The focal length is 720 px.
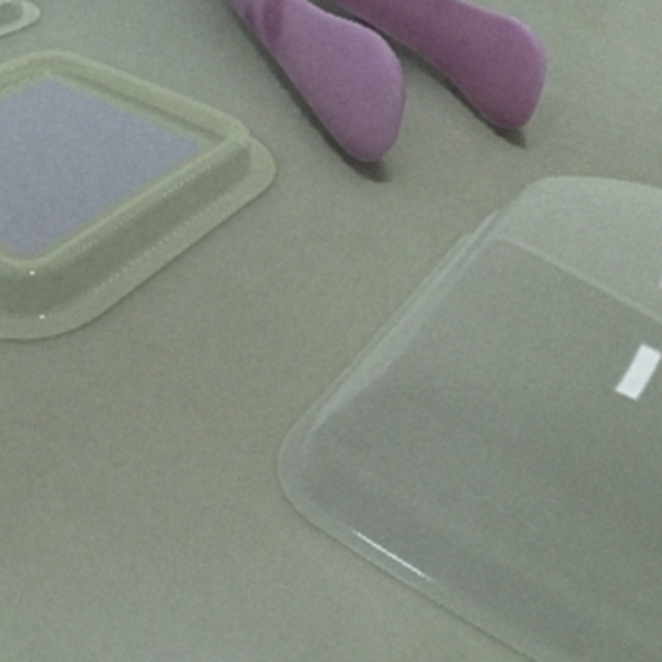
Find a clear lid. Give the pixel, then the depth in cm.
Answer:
(636, 512), 6.5 cm

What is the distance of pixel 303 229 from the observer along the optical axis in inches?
4.73

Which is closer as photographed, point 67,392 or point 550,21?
point 67,392

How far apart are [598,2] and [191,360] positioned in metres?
0.27

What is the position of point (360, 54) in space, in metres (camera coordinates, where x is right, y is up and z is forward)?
(0.006, 0.050, 0.124)

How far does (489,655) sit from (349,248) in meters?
0.07

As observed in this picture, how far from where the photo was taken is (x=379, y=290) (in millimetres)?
113

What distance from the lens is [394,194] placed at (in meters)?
0.13

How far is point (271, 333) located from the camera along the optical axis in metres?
0.10

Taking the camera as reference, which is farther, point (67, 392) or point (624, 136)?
point (624, 136)

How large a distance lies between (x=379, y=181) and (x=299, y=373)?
53 mm

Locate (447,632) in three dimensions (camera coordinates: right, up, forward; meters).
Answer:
(0.013, -0.033, 0.074)

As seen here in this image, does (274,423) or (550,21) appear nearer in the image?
(274,423)

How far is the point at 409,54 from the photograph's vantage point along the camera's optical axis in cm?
18.6

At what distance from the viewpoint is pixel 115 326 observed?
97mm

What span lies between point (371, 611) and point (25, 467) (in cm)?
4.3

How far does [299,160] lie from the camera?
13.6 cm

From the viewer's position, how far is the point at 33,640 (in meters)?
0.06
